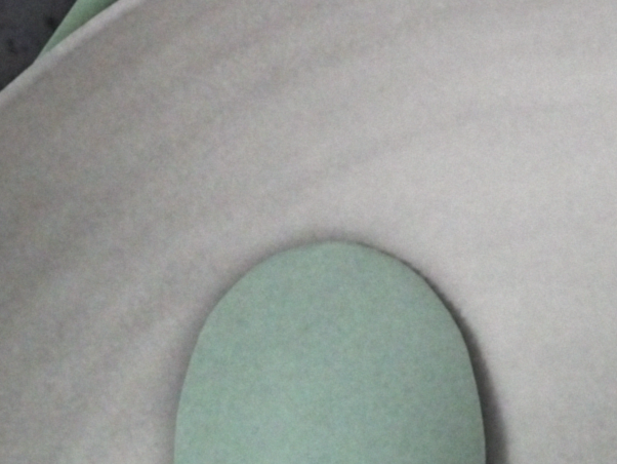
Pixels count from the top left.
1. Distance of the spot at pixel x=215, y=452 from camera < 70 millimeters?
No
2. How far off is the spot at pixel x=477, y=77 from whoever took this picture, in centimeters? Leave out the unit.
19.1
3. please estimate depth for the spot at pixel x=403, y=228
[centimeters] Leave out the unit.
19.2
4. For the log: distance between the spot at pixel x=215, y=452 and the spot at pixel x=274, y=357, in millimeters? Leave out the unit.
13
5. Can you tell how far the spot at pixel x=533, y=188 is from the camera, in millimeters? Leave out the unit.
192
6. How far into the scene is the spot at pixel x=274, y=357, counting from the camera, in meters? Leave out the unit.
0.176
